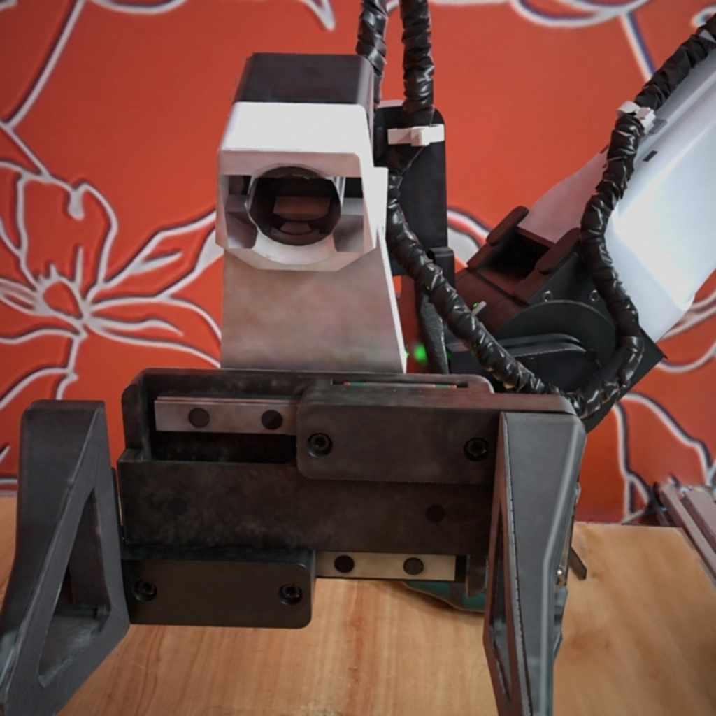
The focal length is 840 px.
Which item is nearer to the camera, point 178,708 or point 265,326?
point 265,326

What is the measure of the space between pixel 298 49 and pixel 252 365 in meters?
0.489

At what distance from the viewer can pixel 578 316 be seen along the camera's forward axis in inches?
11.80

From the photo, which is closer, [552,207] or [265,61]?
[265,61]

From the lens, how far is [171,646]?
528 mm

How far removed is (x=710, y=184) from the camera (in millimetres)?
305

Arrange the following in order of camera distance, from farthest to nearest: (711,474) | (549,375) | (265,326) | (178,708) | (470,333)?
(711,474) > (178,708) > (549,375) > (470,333) > (265,326)

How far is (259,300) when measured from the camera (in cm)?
21.6

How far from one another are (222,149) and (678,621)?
52.0 cm

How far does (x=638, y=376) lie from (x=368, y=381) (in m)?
0.131

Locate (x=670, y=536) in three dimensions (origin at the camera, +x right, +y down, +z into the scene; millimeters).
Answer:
(252, 144, 679)

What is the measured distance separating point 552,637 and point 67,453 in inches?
4.52

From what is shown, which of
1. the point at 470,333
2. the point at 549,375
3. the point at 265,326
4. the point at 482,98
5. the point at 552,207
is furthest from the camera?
the point at 482,98

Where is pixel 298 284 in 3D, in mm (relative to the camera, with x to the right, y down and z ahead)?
(-15, -18, 211)

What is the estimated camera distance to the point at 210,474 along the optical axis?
0.226 metres

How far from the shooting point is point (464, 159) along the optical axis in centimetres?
68.1

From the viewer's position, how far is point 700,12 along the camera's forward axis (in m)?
0.639

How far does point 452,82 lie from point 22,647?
589mm

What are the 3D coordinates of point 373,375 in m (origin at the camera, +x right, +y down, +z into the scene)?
(0.004, 0.005, 0.234)

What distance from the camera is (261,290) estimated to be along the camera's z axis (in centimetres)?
21.4

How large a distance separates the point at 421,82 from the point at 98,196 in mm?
503

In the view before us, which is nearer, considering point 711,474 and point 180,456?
point 180,456

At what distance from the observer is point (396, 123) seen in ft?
0.919
